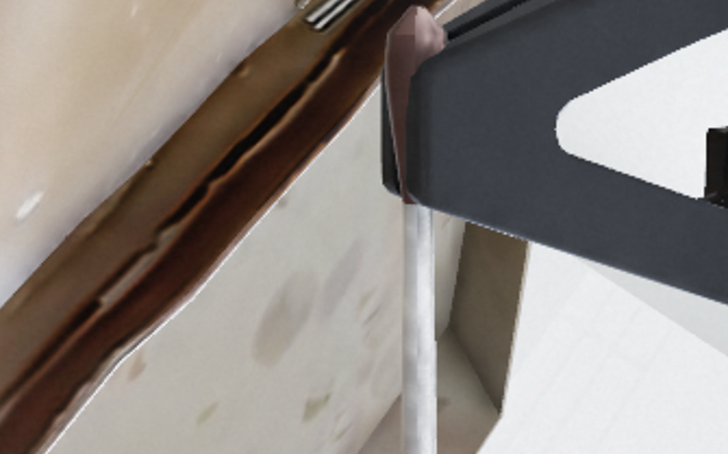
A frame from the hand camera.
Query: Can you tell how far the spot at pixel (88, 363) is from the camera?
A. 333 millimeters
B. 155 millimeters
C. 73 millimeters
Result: A
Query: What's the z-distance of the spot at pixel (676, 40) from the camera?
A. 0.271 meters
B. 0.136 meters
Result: B
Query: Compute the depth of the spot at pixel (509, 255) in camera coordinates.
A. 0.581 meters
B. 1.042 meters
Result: A
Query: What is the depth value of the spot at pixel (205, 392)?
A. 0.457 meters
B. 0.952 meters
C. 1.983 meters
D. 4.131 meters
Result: A
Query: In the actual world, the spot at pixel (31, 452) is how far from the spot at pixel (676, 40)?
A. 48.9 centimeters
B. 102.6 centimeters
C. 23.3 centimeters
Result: C
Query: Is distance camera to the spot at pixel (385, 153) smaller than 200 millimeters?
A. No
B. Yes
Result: B
